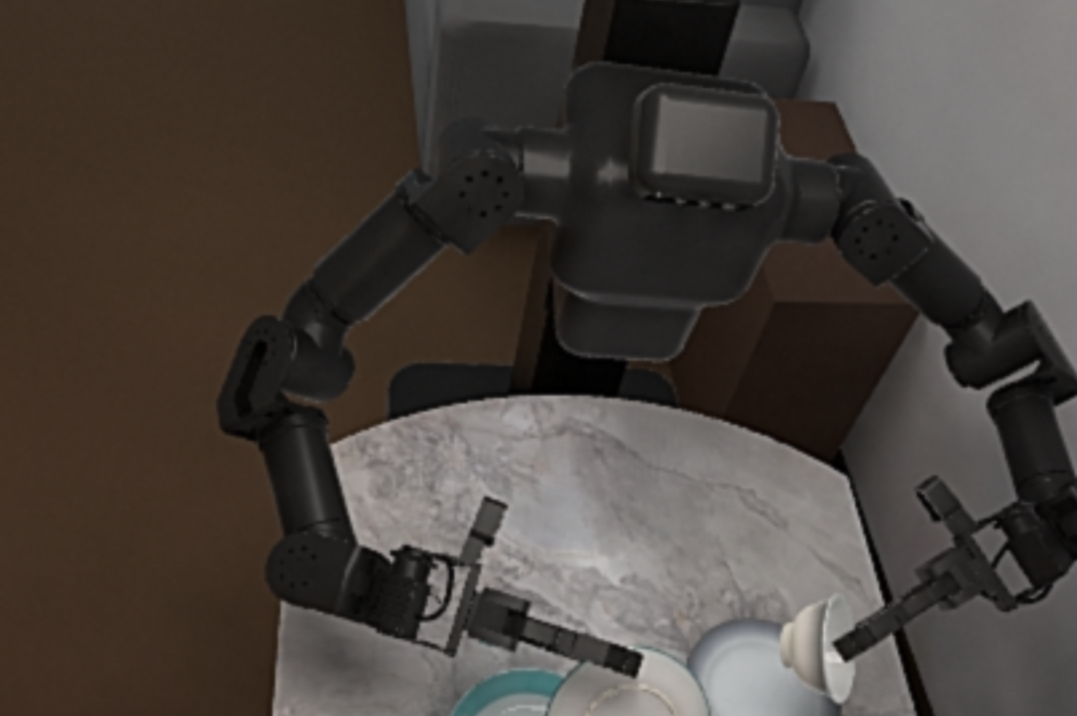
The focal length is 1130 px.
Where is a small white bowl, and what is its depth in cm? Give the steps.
Position in the image: (819, 658)
Opposite edges: (817, 604), (817, 691)
Span in pixels = 691 - 604 = 87 px
Physical span: about 9.3 cm
Distance from the camera = focal length * physical span / span in pixels = 1130 * 9.3 / 87 = 120.8 cm
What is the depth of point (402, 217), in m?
1.243
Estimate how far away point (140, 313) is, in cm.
255.9
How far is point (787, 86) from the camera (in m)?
2.706
